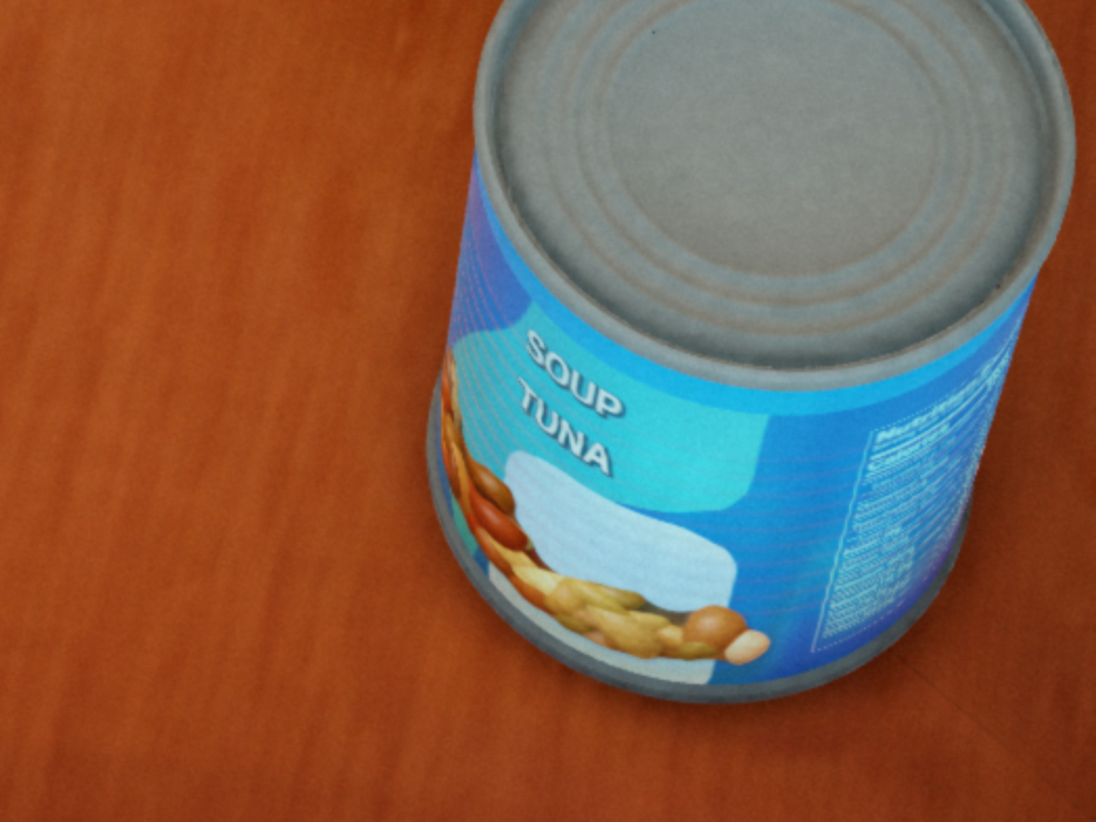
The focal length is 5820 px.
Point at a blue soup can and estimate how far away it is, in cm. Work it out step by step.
Pixel: (839, 561)
Opposite edges: (429, 410), (963, 535)
Size in pixels = sqrt((963 - 429)^2 + (535 - 410)^2) = 548 px
Actual size: about 6.5 cm
Distance from the camera = focal length * actual size / size in pixels = 5820 * 6.5 / 548 = 69.0 cm
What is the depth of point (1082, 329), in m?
0.72
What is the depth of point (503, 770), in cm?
68.9
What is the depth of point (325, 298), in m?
0.72
